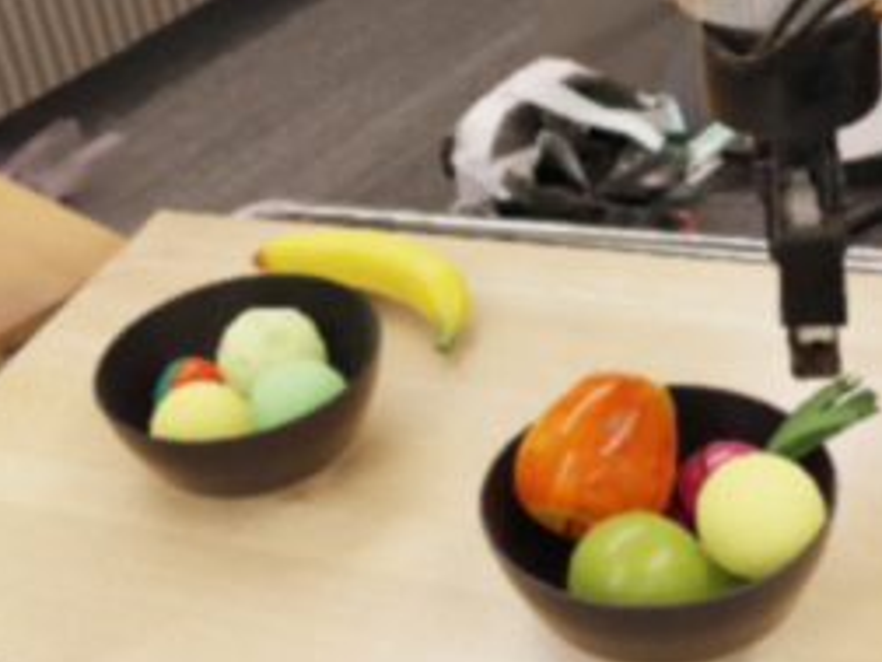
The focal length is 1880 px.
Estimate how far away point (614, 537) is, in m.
0.88
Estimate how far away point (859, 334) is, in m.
1.09
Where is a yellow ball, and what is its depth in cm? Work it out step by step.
Pixel: (733, 523)
Endpoints: (712, 556), (799, 469)
Span in pixels = √((799 - 712)² + (556 - 469)²) = 123 px
Physical span ≈ 5.7 cm
Depth = focal length · physical span / span in pixels = 1880 · 5.7 / 123 = 87.1 cm
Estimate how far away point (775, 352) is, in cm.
109.3
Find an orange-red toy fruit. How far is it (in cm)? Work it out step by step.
Pixel: (586, 467)
Endpoints: (518, 457), (675, 457)
Span in pixels = 675 - 518 = 157 px
Physical span ≈ 7.7 cm
Depth = focal length · physical span / span in pixels = 1880 · 7.7 / 157 = 92.2 cm
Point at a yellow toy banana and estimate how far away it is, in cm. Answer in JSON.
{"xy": [442, 306], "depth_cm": 116.6}
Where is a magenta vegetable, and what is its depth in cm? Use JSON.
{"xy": [803, 432], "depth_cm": 89.4}
